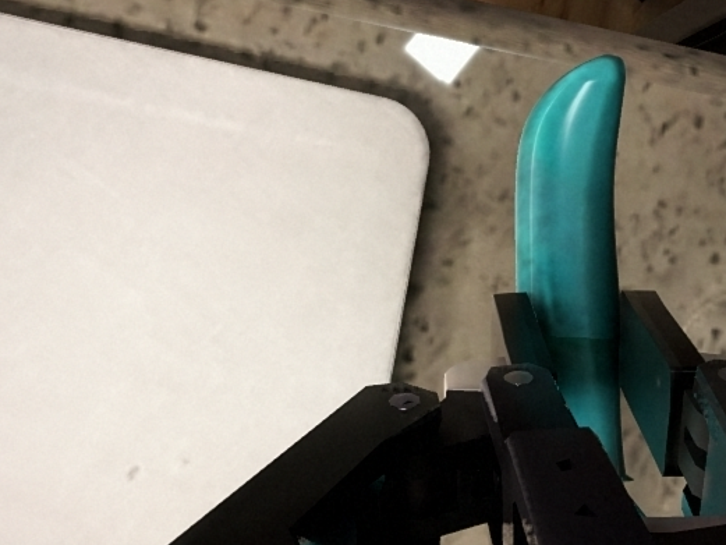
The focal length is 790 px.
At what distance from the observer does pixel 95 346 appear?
0.649ft

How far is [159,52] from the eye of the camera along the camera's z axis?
0.197 metres

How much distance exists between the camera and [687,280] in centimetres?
22.2

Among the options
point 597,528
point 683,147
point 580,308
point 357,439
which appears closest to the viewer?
point 597,528

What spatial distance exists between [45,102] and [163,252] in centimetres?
4.5

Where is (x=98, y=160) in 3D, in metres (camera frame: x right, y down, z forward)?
(-0.064, -0.027, 0.197)

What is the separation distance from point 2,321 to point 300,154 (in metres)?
0.081

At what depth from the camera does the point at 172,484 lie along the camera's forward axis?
0.201 metres

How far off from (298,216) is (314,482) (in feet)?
0.358

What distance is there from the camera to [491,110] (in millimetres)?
215

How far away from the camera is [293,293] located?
0.664ft

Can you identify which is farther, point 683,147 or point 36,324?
point 683,147

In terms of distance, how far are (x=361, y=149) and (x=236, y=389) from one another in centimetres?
6.8

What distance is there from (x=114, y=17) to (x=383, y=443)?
0.146 metres

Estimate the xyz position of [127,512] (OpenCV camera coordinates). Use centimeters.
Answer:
(-5.7, 5.8, 20.0)

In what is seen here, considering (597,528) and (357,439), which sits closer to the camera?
(597,528)

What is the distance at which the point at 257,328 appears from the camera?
0.202m

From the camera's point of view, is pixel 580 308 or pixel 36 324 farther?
pixel 36 324

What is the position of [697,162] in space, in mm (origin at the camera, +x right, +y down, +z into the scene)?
(97, -32, 221)

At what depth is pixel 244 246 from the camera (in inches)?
7.90

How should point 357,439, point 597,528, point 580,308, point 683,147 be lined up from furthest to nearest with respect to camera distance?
1. point 683,147
2. point 580,308
3. point 357,439
4. point 597,528

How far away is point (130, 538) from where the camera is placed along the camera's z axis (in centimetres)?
20.0

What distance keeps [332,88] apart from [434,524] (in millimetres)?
120
